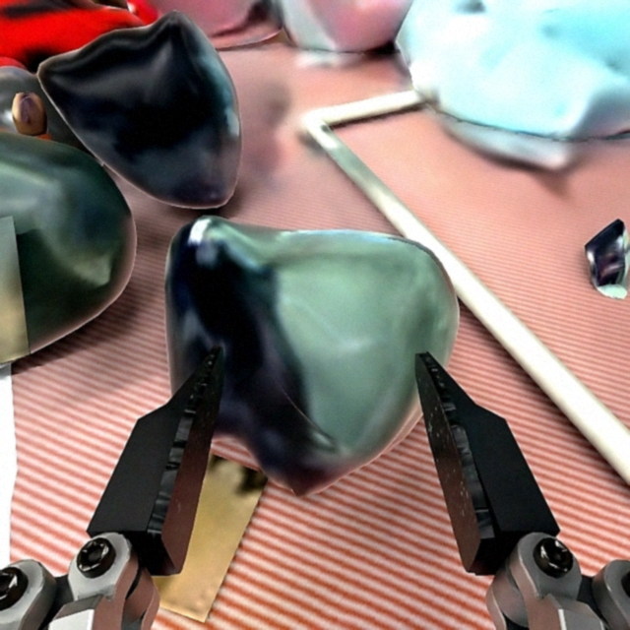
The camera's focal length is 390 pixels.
The fingertips would draw level with the spot at pixel column 32, row 148 after a forward move of 154 mm.
Seen from the wrist camera, the spot at pixel column 71, row 59 is offset from the fingertips by 185 mm to the left.
The spot at pixel column 575, row 458 is located 208 mm from the end effector's fingertips.
